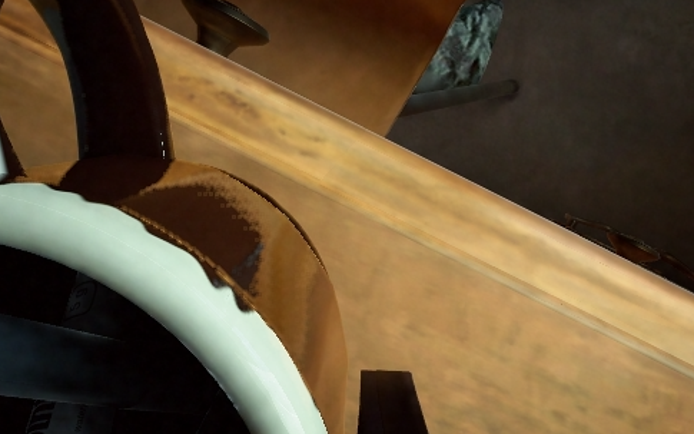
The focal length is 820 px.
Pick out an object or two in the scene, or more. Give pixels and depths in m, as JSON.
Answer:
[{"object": "pen", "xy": [22, 361], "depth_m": 0.090}]

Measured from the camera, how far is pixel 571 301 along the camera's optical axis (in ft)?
0.605

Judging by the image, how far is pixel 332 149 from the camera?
0.183 m

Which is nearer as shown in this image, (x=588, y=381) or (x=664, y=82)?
(x=588, y=381)

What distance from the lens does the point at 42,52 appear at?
17.8 cm

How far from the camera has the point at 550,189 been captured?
90.4cm

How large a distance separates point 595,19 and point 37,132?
31.50 inches

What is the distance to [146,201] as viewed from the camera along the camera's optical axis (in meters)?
0.090

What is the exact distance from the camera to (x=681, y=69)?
884 millimetres

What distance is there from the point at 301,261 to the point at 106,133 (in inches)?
1.43

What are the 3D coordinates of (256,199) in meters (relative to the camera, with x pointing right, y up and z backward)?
(-0.014, 0.003, -0.129)

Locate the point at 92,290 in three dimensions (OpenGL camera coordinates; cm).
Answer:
(-3.9, -1.1, -12.6)

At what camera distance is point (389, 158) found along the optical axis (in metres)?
0.185

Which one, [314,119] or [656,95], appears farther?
[656,95]

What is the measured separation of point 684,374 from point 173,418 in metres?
0.112

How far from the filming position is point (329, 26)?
1.678ft

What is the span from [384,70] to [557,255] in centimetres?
34.4
